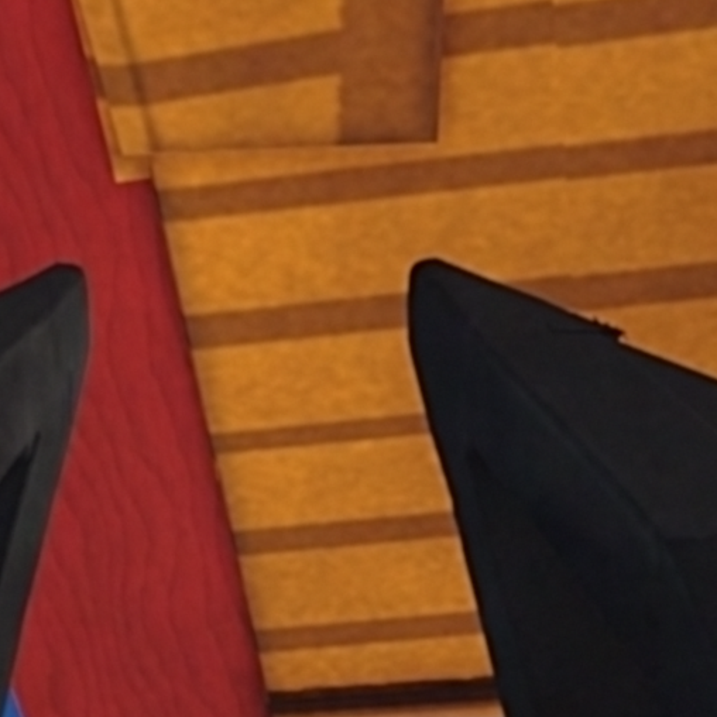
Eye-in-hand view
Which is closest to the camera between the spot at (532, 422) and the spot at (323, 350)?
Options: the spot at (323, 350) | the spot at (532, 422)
the spot at (532, 422)
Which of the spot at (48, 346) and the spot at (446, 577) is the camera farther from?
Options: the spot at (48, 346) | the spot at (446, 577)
the spot at (446, 577)
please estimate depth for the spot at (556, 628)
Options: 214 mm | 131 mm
131 mm
